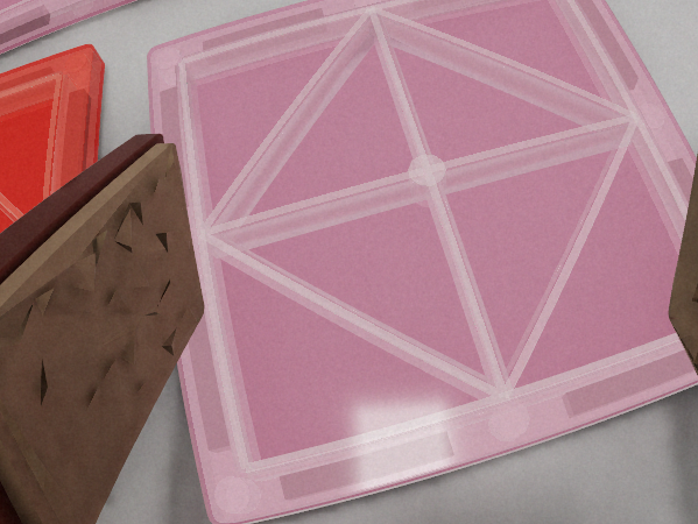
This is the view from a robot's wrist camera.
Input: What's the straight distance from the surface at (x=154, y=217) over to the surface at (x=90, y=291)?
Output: Close to 0.6 inches.
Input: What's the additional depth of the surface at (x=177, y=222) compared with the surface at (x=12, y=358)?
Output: The surface at (x=177, y=222) is 1.2 inches farther back.
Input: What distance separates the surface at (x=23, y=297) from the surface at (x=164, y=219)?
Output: approx 1.0 inches
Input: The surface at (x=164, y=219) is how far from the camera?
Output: It's roughly 2.6 inches from the lens.
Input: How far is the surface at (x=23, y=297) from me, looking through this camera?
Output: Depth: 1.6 inches.
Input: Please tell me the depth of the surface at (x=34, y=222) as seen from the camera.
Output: Looks like 2.0 inches.
